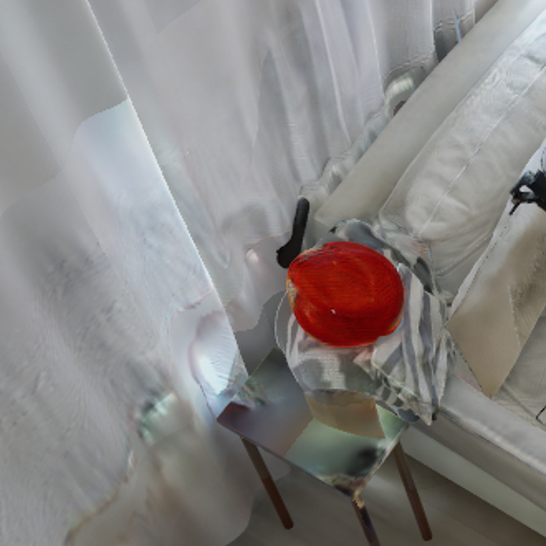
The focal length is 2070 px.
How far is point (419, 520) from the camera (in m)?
4.546
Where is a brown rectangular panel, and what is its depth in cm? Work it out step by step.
Pixel: (361, 406)
Edge pixels: (307, 401), (380, 419)
Apparent size = sqrt((380 - 307)^2 + (419 - 401)^2) = 75 px
Physical size ≈ 14.9 cm
Depth = focal length * physical size / apparent size = 2070 * 14.9 / 75 = 411.2 cm
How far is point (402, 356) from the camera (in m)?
4.047
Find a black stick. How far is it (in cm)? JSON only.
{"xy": [300, 219], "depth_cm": 423.4}
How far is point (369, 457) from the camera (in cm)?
415.4
